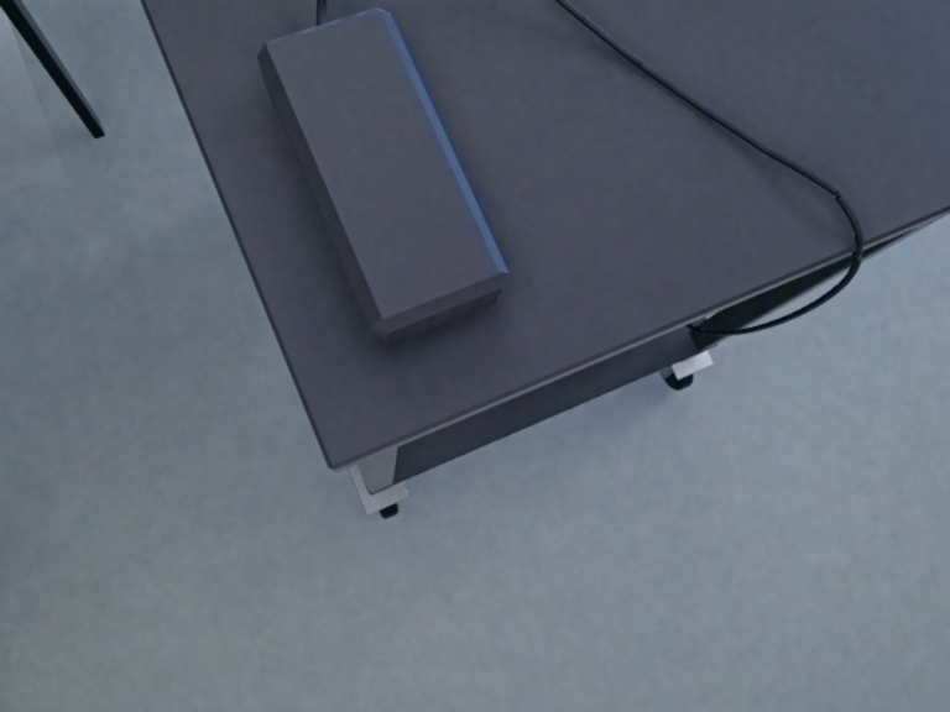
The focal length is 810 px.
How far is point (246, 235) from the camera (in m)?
0.363
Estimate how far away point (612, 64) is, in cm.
40.1
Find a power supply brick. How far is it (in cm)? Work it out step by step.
Pixel: (340, 74)
Edge pixels: (321, 24), (447, 322)
Apparent size = sqrt((447 - 321)^2 + (322 - 24)^2) = 324 px
True size: about 14.1 cm
Distance = focal length * true size / apparent size = 810 * 14.1 / 324 = 35.2 cm
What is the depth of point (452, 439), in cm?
91.4
